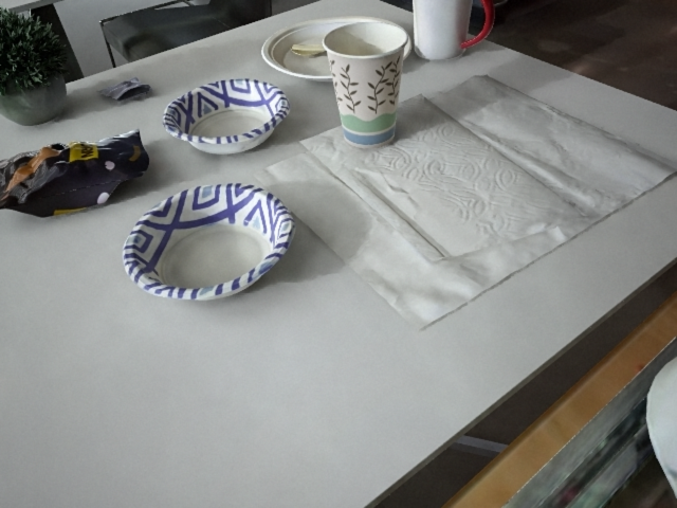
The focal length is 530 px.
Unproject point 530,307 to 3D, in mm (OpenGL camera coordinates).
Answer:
(154, -43, -430)

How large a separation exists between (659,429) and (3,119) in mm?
826

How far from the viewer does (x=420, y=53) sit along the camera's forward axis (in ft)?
2.529

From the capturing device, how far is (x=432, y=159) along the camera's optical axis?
0.583 metres

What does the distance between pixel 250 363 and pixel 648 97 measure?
2192 mm

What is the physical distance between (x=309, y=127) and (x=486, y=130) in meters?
0.211

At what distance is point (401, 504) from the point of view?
3.410 feet

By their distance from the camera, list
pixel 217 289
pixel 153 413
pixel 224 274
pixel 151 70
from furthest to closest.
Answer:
pixel 151 70 > pixel 224 274 > pixel 217 289 > pixel 153 413

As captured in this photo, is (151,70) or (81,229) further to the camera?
(151,70)

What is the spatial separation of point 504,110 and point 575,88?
11.4 cm

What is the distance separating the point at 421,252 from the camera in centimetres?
47.8

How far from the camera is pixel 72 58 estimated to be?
1502 millimetres

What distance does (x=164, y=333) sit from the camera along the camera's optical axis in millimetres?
438

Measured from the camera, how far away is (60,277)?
1.628ft

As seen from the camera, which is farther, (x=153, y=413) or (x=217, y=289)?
(x=217, y=289)

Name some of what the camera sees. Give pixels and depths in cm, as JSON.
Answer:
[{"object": "white paper towel", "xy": [513, 126], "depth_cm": 61.8}, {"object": "patterned paper cup", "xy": [363, 50], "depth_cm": 59.5}, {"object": "green plant", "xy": [39, 101], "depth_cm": 68.2}, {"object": "blue patterned paper bowl", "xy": [225, 114], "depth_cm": 69.2}, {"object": "black snack bag", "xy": [124, 162], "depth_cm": 56.0}, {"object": "white napkin", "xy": [439, 217], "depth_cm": 51.2}]

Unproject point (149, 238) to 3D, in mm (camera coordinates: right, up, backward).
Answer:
(-172, 14, -487)

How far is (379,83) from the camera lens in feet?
1.781
